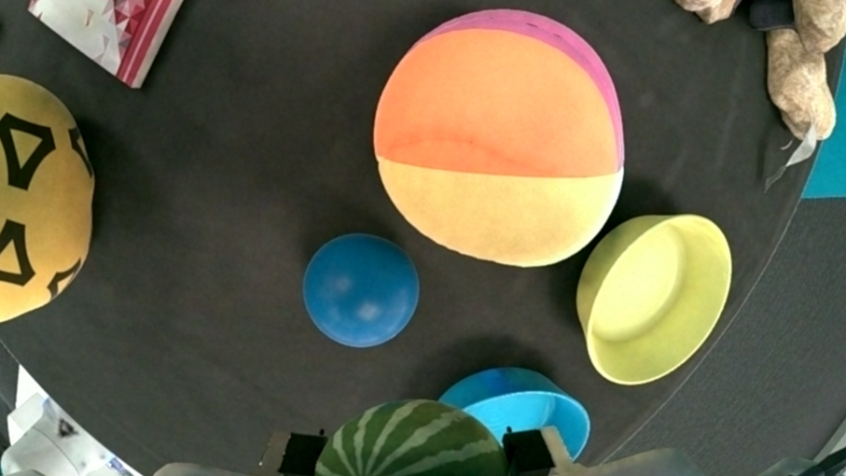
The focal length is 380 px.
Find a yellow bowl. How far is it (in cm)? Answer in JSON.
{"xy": [637, 300], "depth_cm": 23.0}
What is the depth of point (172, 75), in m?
0.21
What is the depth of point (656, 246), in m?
0.22
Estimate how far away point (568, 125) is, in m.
0.11
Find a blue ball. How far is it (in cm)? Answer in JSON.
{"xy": [353, 301], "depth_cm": 16.7}
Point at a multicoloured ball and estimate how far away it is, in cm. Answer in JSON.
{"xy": [505, 216], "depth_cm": 11.8}
